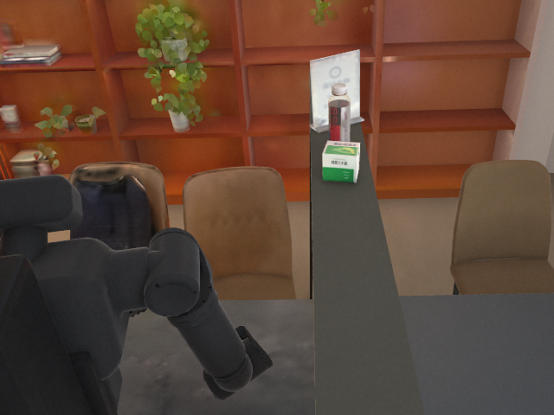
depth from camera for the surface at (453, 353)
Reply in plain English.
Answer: Looking through the camera, the surface at (453, 353) is about 4.4 feet away.
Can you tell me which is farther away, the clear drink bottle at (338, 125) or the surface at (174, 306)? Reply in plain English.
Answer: Depth comparison of the clear drink bottle at (338, 125) and the surface at (174, 306): the farther is the clear drink bottle at (338, 125).
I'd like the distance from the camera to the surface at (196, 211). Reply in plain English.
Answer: The surface at (196, 211) lies at roughly 6.6 feet from the camera.
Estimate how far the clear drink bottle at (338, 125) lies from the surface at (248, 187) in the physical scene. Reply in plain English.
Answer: Measured point to point, the surface at (248, 187) and the clear drink bottle at (338, 125) are 2.4 feet apart.
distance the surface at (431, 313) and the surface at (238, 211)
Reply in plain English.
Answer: The actual distance between the surface at (431, 313) and the surface at (238, 211) is close to 2.8 feet.
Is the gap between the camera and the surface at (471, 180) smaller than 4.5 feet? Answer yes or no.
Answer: no
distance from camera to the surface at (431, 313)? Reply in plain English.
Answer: The depth at the surface at (431, 313) is 4.8 feet.
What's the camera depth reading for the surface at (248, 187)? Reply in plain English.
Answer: The surface at (248, 187) sits 6.6 feet from the camera.
